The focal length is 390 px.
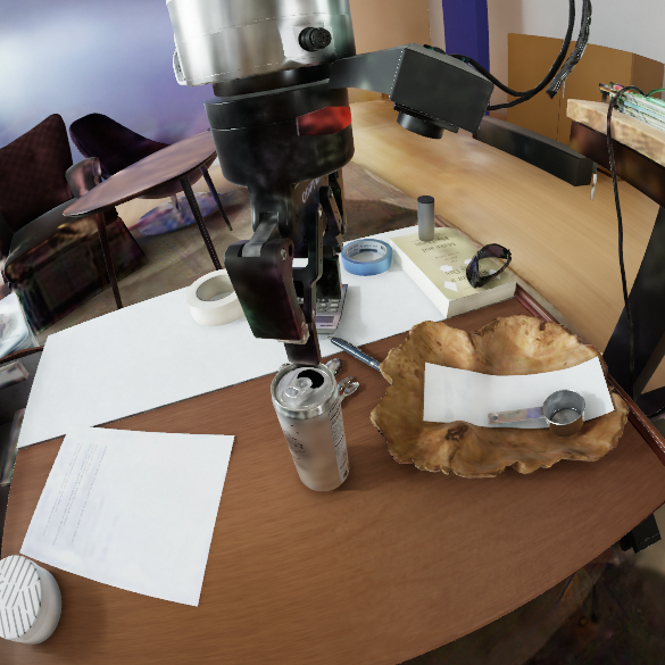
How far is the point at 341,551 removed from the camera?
13.85 inches

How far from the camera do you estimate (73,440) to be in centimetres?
47.7

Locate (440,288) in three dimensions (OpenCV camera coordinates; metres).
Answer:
(0.167, -0.069, 0.594)

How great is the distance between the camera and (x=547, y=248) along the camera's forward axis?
1.48 metres

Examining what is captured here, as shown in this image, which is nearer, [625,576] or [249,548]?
[249,548]

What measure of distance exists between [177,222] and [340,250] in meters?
1.99

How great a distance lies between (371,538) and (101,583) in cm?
30.9

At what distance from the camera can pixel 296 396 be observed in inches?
12.18

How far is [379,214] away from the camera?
175.9 cm

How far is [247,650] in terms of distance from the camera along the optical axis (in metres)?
0.28

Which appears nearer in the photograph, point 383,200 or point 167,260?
point 167,260

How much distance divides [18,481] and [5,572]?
0.575 feet

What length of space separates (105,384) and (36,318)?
4.027 feet

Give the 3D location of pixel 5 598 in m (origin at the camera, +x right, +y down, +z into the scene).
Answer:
(-0.371, 0.301, 0.262)

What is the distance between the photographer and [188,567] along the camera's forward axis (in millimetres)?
344

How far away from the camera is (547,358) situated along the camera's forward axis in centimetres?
47.2

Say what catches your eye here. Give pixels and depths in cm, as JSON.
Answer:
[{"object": "white paper sheet", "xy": [85, 505], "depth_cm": 40.1}, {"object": "long white sheet", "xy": [136, 354], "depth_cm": 60.4}, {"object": "silver can", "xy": [313, 439], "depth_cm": 32.7}, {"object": "brown wooden bowl", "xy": [460, 455], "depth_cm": 37.1}]

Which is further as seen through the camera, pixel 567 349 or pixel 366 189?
pixel 366 189
